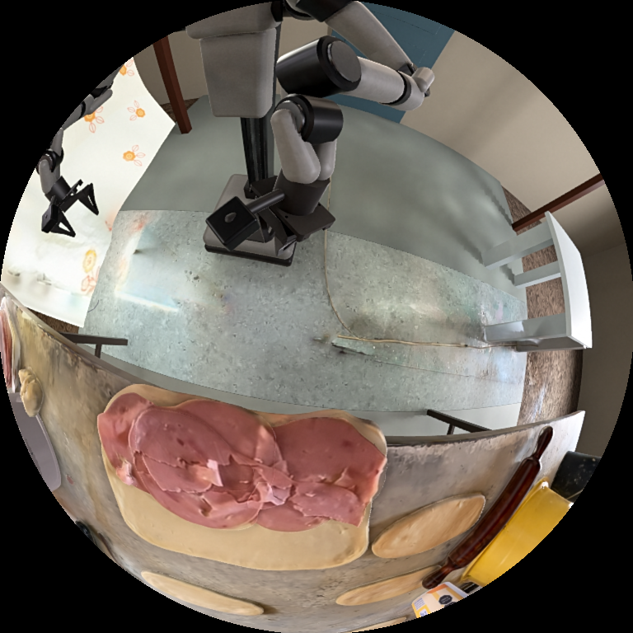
Along the viewing axis, the spot at [449, 213] lies beyond the spot at [169, 408] by 1.29 metres.
The photo places the spot at [360, 422] at a depth of 0.19 metres.
Measured from the camera, the large dough sheet @ [330, 546] is 0.16 metres away.
